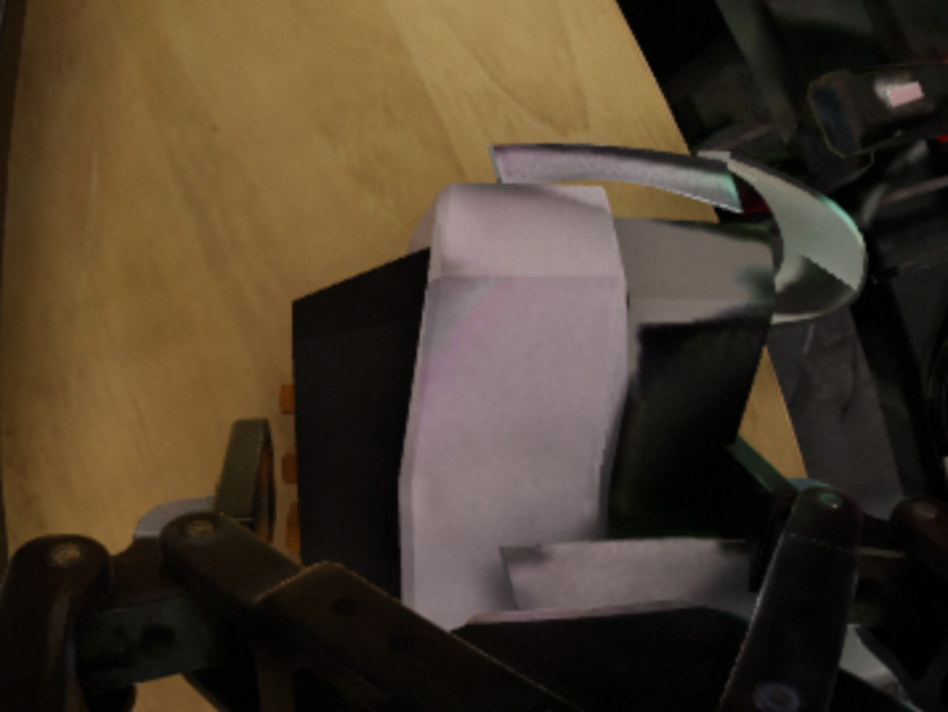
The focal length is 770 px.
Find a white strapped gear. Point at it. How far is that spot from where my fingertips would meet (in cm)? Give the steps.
Where the fingertips would meet: at (471, 430), depth ~ 16.6 cm
White strapped gear: at (641, 344), depth ~ 13.5 cm
Ahead = object depth - fingertip depth = 13.5 - 16.6 = -3.1 cm
Right of the fingertips ~ 2.8 cm
Down from the fingertips ~ -1.6 cm
Straight-line distance = sqrt(ahead**2 + right**2 + down**2) = sqrt((-3.1)**2 + 2.8**2 + (-1.6)**2) = 4.5 cm
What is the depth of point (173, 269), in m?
0.206
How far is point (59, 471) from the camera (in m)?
0.206
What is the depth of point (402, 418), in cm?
14.2
